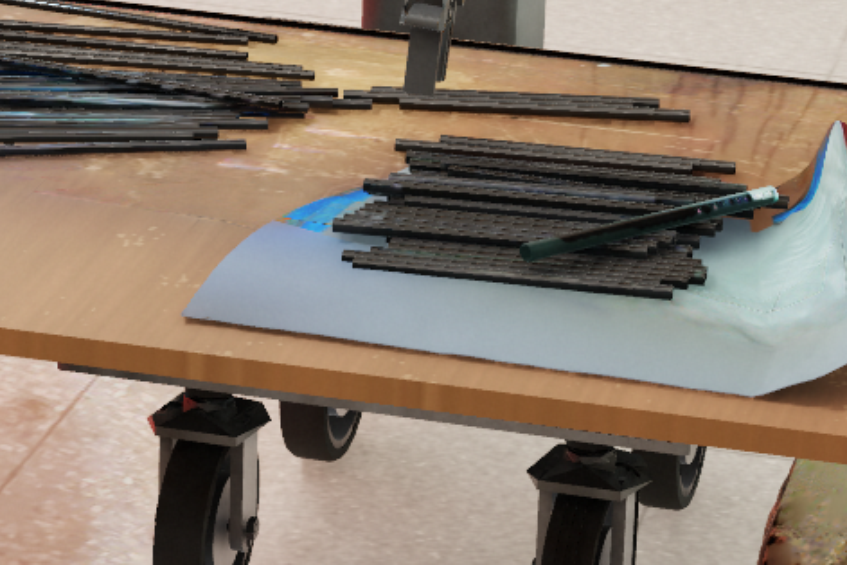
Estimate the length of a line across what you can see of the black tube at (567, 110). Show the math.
Actual size ~ 22.8 cm
Opposite edges: (399, 103), (690, 116)
Apparent size = sqrt((690 - 399)**2 + (116 - 103)**2) = 291 px
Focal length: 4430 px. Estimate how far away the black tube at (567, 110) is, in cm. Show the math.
Distance from the camera = focal length * actual size / apparent size = 4430 * 22.8 / 291 = 347.1 cm
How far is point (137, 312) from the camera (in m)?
3.053
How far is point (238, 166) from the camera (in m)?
3.334
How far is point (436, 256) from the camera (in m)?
3.142
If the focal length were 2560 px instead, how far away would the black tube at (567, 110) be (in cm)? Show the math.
Distance from the camera = focal length * actual size / apparent size = 2560 * 22.8 / 291 = 200.6 cm
